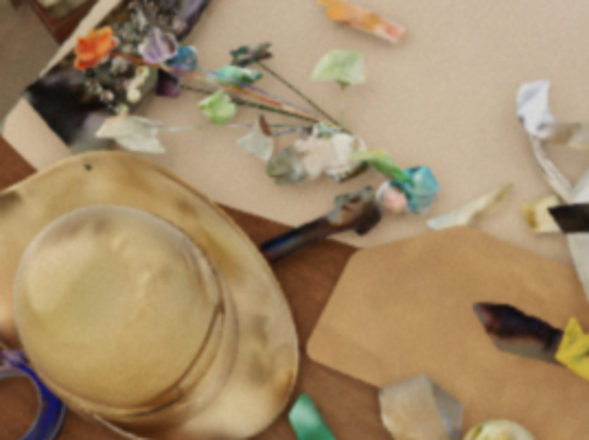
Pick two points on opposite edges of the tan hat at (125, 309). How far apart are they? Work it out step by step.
Physical size ≈ 22.8 cm
Opposite edges: (52, 393), (216, 205)
Size in the image = √((216 - 52)² + (393 - 205)²) = 249 px
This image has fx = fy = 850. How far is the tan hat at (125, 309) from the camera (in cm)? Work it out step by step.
Distance from the camera = focal length · physical size / size in the image = 850 · 22.8 / 249 = 77.8 cm
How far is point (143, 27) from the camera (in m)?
0.924
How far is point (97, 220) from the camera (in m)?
0.734
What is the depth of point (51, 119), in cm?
89.1
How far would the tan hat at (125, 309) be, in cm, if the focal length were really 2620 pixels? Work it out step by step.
Distance from the camera = focal length · physical size / size in the image = 2620 · 22.8 / 249 = 239.9 cm
